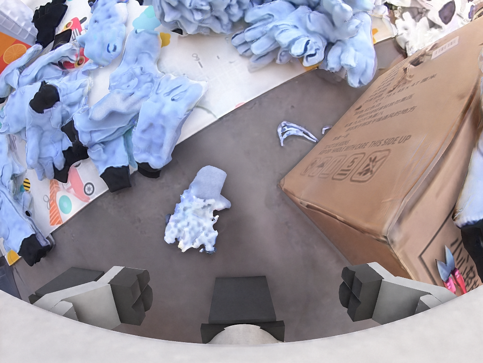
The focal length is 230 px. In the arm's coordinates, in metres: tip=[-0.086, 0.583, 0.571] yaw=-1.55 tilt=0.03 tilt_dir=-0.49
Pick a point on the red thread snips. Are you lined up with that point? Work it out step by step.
Red thread snips: pixel (447, 272)
Going straight down, the gripper lands at: (238, 182)
Offset right in the image ~ 0.175 m
Offset up in the image ~ -0.043 m
Image right, in the arm's axes = (cos(yaw), sin(yaw)) = (cos(-1.55), sin(-1.55)) = (0.021, -1.000)
Image up, in the arm's axes = (-sin(yaw), cos(yaw)) = (1.000, 0.021)
Move = offset right * image right + offset up * image up = 0.175 * (0.021, -1.000) + (-0.043) * (1.000, 0.021) = (-0.039, -0.176) m
New position = tip + move = (-0.086, 0.583) + (-0.039, -0.176) = (-0.125, 0.407) m
Length of the move = sqrt((-0.039)**2 + (-0.176)**2) = 0.180 m
Lined up (within 0.02 m)? 0.180 >= 0.02, so no
